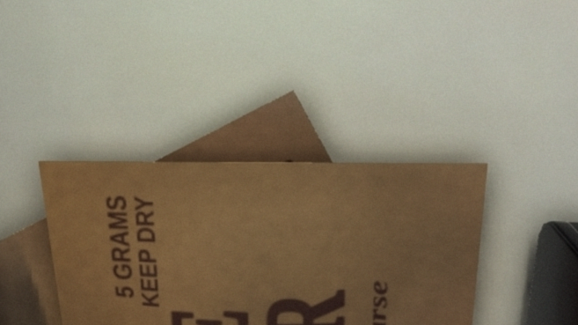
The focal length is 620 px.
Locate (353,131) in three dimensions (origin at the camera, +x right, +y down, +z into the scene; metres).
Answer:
(0.008, -0.004, 0.074)

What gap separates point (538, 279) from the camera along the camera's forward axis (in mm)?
67

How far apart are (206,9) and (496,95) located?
3.5cm

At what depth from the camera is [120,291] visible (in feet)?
0.242

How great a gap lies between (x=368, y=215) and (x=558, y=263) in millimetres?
21

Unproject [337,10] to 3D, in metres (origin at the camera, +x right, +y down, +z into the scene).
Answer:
(0.006, -0.017, 0.070)

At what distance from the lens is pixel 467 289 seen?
0.236 ft

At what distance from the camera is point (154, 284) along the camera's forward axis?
2.86 inches

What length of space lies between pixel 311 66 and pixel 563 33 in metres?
0.028

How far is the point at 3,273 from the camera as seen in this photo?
0.270 ft

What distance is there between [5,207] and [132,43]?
30 millimetres

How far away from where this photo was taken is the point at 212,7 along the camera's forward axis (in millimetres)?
73

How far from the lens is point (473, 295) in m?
0.072

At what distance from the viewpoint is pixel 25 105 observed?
81 millimetres

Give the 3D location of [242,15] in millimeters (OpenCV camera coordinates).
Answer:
(-5, -17, 72)

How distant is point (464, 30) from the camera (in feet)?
0.224

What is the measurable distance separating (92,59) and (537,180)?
5.6 cm
